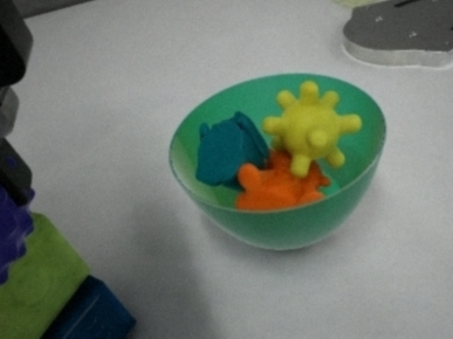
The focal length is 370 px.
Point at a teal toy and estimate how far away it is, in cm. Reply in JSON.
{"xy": [224, 140], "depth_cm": 27.4}
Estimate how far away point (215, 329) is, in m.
0.242
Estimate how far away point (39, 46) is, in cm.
68.7
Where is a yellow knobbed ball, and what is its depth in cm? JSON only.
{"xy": [303, 130], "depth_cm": 26.2}
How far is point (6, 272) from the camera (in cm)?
13.4
